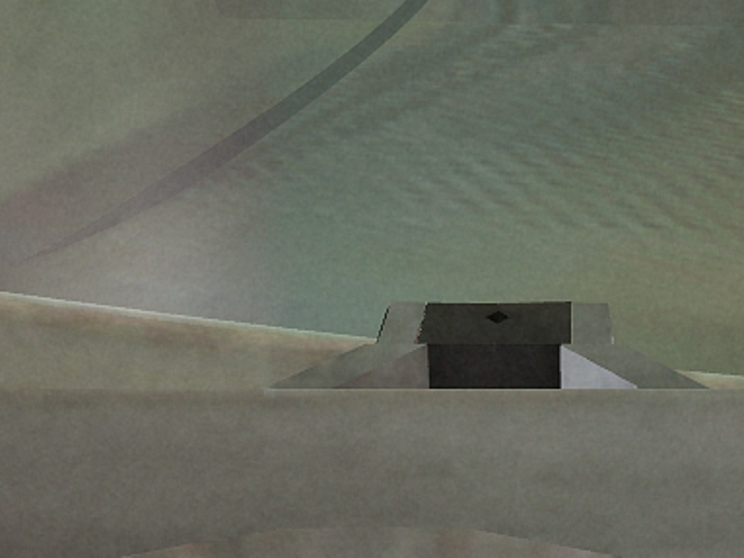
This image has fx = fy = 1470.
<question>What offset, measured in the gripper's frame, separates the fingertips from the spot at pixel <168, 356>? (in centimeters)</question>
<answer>left: 7.0 / down: 3.8 / forward: 8.6</answer>
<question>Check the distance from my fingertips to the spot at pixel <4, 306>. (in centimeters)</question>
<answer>15.1</answer>
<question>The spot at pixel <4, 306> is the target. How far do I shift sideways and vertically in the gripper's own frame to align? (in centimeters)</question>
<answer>left: 10.8 / down: 3.3</answer>
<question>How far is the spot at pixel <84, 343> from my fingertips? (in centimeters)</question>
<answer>13.2</answer>
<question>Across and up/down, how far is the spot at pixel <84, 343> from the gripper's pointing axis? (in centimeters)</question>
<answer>left: 8.9 / down: 3.7</answer>
